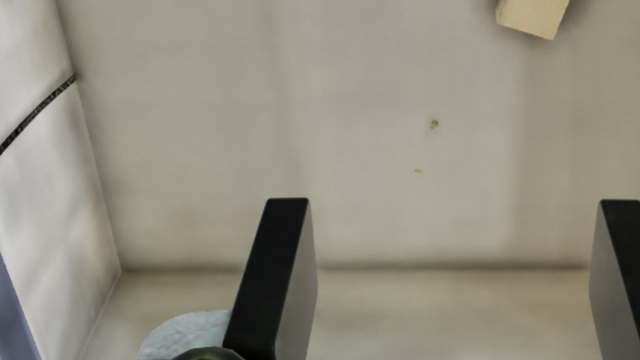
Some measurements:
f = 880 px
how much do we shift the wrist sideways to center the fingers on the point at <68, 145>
Maybe 16.8 cm left.

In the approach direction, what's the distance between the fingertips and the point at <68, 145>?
About 21.5 cm along the axis.

